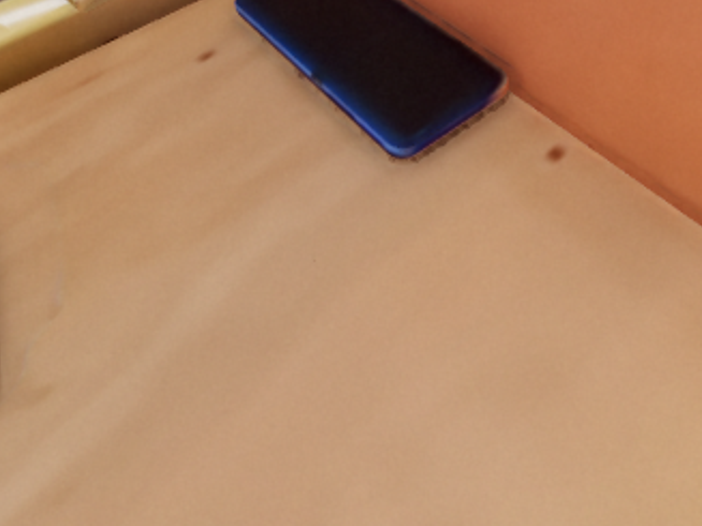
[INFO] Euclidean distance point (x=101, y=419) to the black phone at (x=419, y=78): 0.204 metres
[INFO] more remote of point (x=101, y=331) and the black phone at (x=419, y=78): the black phone at (x=419, y=78)
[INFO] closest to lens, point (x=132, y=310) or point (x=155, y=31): point (x=132, y=310)
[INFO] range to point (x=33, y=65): 0.325 metres
